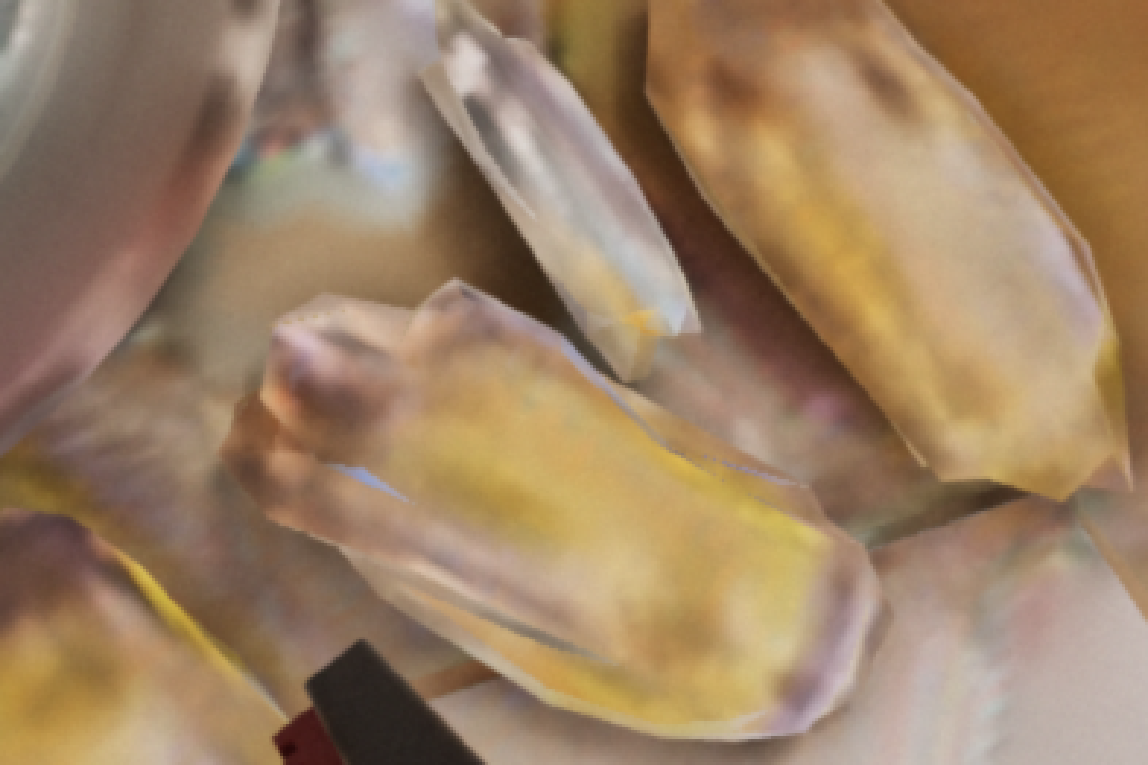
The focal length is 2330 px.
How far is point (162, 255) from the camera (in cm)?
22.6
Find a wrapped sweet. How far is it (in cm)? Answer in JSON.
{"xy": [606, 486], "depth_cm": 22.7}
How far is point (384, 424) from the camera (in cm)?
22.9
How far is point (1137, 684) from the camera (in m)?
0.233
